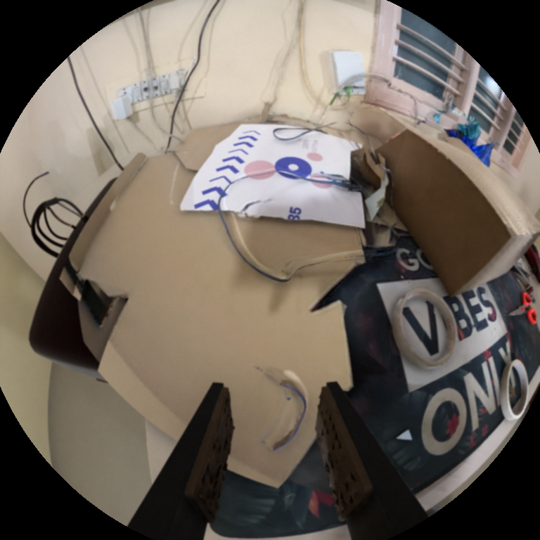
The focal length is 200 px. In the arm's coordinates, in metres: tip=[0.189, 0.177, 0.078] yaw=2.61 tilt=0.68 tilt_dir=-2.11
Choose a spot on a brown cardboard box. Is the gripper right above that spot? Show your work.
Brown cardboard box: at (470, 242)
Where the gripper would land: (271, 405)
Gap right in the picture ~ 0.211 m
Gap up in the picture ~ 0.113 m
Picture right, in the arm's axes = (cos(yaw), sin(yaw)) = (cos(2.61), sin(2.61)) = (-0.862, 0.507)
Picture up, in the arm's axes = (-sin(yaw), cos(yaw)) = (-0.507, -0.862)
Move = gap right * picture right + gap up * picture up = 0.211 * (-0.862, 0.507) + 0.113 * (-0.507, -0.862) = (-0.239, 0.010) m
New position = tip + move = (0.189, 0.177) + (-0.239, 0.010) = (-0.050, 0.187) m
Length of the move = sqrt((-0.239)**2 + 0.010**2) = 0.239 m
Lined up (within 0.02 m)? 0.239 >= 0.02, so no
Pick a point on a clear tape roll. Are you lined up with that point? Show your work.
Clear tape roll: at (396, 328)
Where the gripper would land: (271, 405)
Gap right in the picture ~ 0.113 m
Gap up in the picture ~ 0.055 m
Picture right, in the arm's axes = (cos(yaw), sin(yaw)) = (cos(2.61), sin(2.61)) = (-0.862, 0.507)
Picture up, in the arm's axes = (-sin(yaw), cos(yaw)) = (-0.507, -0.862)
Move = gap right * picture right + gap up * picture up = 0.113 * (-0.862, 0.507) + 0.055 * (-0.507, -0.862) = (-0.125, 0.010) m
New position = tip + move = (0.189, 0.177) + (-0.125, 0.010) = (0.064, 0.187) m
Length of the move = sqrt((-0.125)**2 + 0.010**2) = 0.125 m
Lined up (within 0.02 m)? 0.125 >= 0.02, so no
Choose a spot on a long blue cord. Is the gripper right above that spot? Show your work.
Long blue cord: at (346, 185)
Where the gripper would land: (271, 405)
Gap right in the picture ~ 0.106 m
Gap up in the picture ~ 0.252 m
Picture right, in the arm's axes = (cos(yaw), sin(yaw)) = (cos(2.61), sin(2.61)) = (-0.862, 0.507)
Picture up, in the arm's axes = (-sin(yaw), cos(yaw)) = (-0.507, -0.862)
Move = gap right * picture right + gap up * picture up = 0.106 * (-0.862, 0.507) + 0.252 * (-0.507, -0.862) = (-0.219, -0.163) m
New position = tip + move = (0.189, 0.177) + (-0.219, -0.163) = (-0.030, 0.014) m
Length of the move = sqrt((-0.219)**2 + (-0.163)**2) = 0.273 m
Lined up (within 0.02 m)? 0.273 >= 0.02, so no
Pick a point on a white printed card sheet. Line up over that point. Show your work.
White printed card sheet: at (327, 153)
Where the gripper would land: (271, 405)
Gap right in the picture ~ 0.095 m
Gap up in the picture ~ 0.343 m
Picture right, in the arm's axes = (cos(yaw), sin(yaw)) = (cos(2.61), sin(2.61)) = (-0.862, 0.507)
Picture up, in the arm's axes = (-sin(yaw), cos(yaw)) = (-0.507, -0.862)
Move = gap right * picture right + gap up * picture up = 0.095 * (-0.862, 0.507) + 0.343 * (-0.507, -0.862) = (-0.256, -0.248) m
New position = tip + move = (0.189, 0.177) + (-0.256, -0.248) = (-0.067, -0.071) m
Length of the move = sqrt((-0.256)**2 + (-0.248)**2) = 0.356 m
Lined up to begin with (within 0.02 m)? 0.356 >= 0.02, so no
